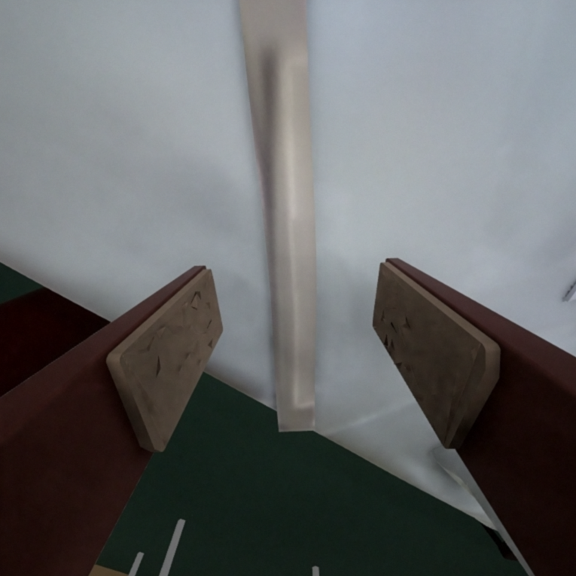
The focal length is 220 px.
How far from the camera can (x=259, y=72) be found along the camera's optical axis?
0.074 metres

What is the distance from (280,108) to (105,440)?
10.0 centimetres

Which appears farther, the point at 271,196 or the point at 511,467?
the point at 271,196

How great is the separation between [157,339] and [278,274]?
0.069m

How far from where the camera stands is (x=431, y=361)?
0.134ft

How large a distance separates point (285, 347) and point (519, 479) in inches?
3.91

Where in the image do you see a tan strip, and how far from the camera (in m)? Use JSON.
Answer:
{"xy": [282, 149], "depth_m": 0.083}

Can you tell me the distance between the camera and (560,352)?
0.088 feet

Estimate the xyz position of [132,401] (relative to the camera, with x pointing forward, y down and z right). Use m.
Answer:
(0.034, 0.017, -0.024)

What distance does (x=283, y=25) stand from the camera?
0.228 ft

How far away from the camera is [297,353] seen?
123 millimetres

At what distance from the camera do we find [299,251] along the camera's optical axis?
3.91 inches

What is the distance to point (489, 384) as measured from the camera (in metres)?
0.030

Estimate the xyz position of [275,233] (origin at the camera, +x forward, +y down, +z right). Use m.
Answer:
(0.096, -0.024, -0.005)

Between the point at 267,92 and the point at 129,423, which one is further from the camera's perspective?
the point at 267,92

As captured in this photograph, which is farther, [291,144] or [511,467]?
[291,144]

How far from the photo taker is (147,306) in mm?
43

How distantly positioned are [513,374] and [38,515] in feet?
0.182
